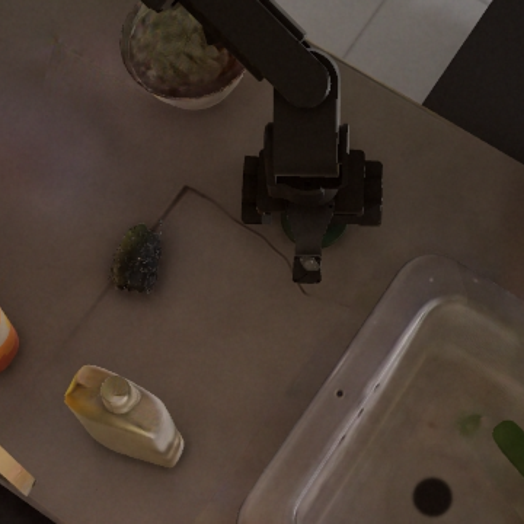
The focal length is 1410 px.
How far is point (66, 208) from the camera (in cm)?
146.7
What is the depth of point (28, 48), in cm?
153.6
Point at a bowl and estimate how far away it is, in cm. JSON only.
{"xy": [189, 102], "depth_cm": 143.6}
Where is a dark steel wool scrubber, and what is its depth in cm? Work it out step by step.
Position in the image: (141, 243)
Opposite edges: (131, 292), (145, 225)
Size in pixels = sqrt((145 - 131)**2 + (292 - 225)**2) = 68 px
True size ~ 7.0 cm
Depth = focal length * true size / size in pixels = 1410 * 7.0 / 68 = 145.1 cm
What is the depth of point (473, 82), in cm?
214.6
